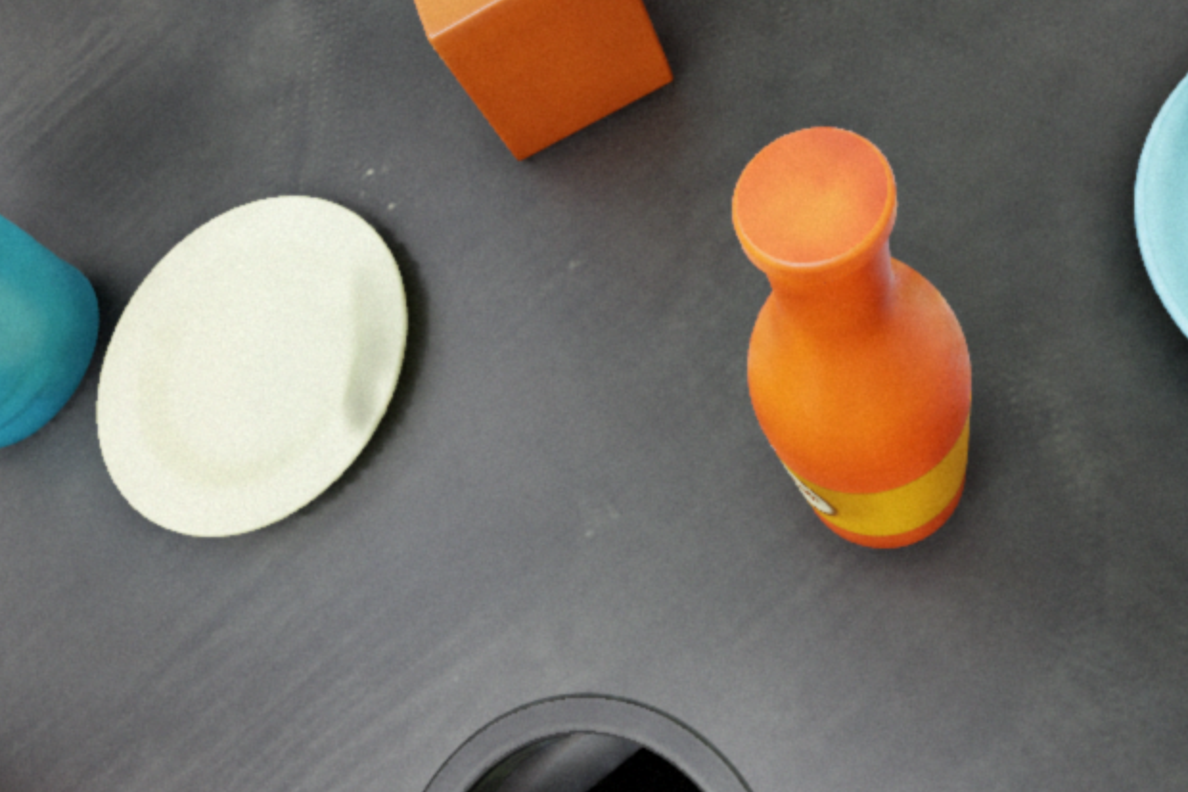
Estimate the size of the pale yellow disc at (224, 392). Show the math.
Actual size ≈ 9.6 cm
Opposite edges: (122, 495), (381, 236)
Size in pixels = √((381 - 122)² + (495 - 236)²) = 366 px
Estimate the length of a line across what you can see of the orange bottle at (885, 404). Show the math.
Actual size ≈ 3.0 cm
Opposite edges: (768, 439), (971, 380)
Size in pixels = √((971 - 768)² + (439 - 380)²) = 211 px
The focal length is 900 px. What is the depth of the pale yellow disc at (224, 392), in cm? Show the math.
Depth = focal length × actual size / size in pixels = 900 × 9.6 / 366 = 23.6 cm
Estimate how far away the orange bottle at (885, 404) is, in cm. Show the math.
Depth = focal length × actual size / size in pixels = 900 × 3.0 / 211 = 12.8 cm
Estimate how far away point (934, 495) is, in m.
0.153
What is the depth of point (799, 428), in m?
0.123
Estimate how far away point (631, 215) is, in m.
0.228
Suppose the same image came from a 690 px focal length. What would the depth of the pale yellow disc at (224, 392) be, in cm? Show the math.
Depth = focal length × actual size / size in pixels = 690 × 9.6 / 366 = 18.1 cm
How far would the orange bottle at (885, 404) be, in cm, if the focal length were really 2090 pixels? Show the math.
Depth = focal length × actual size / size in pixels = 2090 × 3.0 / 211 = 29.7 cm
